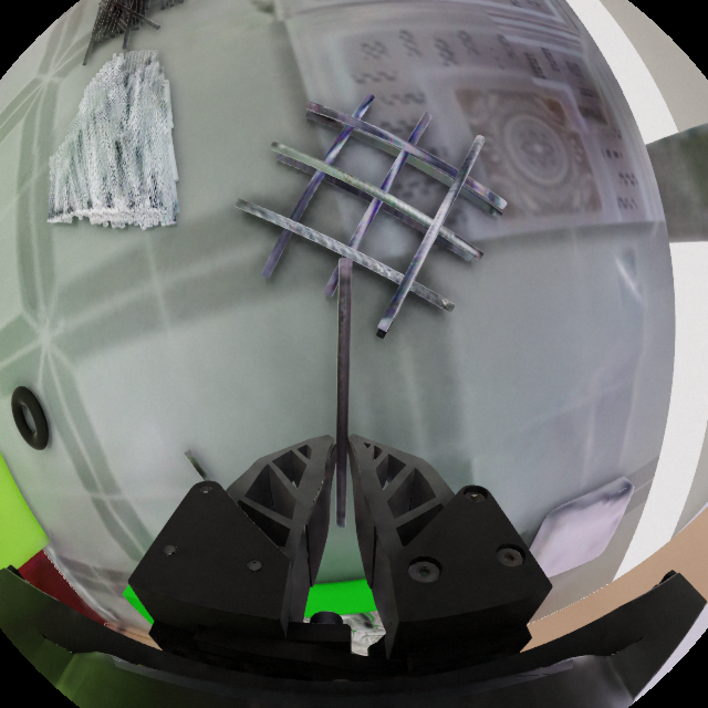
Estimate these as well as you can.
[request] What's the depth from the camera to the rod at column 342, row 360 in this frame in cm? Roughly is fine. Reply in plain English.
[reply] Along the camera's viewing axis, the rod at column 342, row 360 is 11 cm out.
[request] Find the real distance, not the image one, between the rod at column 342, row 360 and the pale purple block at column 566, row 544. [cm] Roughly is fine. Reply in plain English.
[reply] The vector from the rod at column 342, row 360 to the pale purple block at column 566, row 544 has a length of 24 cm.
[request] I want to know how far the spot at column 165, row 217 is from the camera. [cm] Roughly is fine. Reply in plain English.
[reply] In this image, the depth of the spot at column 165, row 217 is roughly 14 cm.
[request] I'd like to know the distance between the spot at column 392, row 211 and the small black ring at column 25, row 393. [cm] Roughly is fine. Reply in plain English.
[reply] The actual distance between the spot at column 392, row 211 and the small black ring at column 25, row 393 is close to 31 cm.
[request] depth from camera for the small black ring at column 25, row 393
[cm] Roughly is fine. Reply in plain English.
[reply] From the lens, the small black ring at column 25, row 393 is about 15 cm away.
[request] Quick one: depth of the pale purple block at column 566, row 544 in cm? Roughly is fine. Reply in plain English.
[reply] The depth of the pale purple block at column 566, row 544 is 18 cm.
